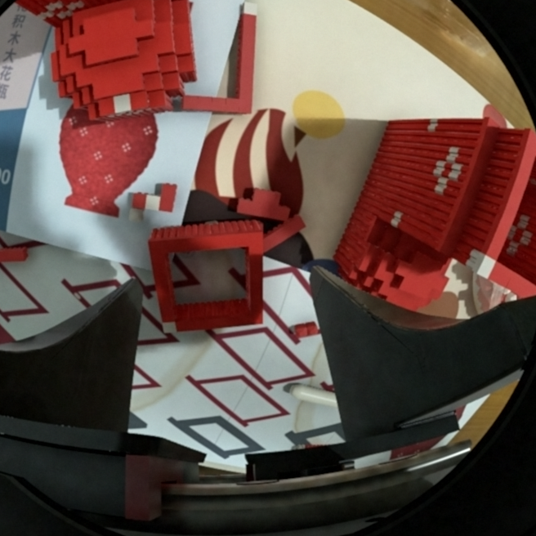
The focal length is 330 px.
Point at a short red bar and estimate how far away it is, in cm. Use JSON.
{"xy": [279, 233], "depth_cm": 17.8}
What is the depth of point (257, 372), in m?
0.215
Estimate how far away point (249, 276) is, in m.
0.169
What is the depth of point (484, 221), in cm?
9.4
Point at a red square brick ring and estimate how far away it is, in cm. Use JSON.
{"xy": [222, 237], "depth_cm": 15.8}
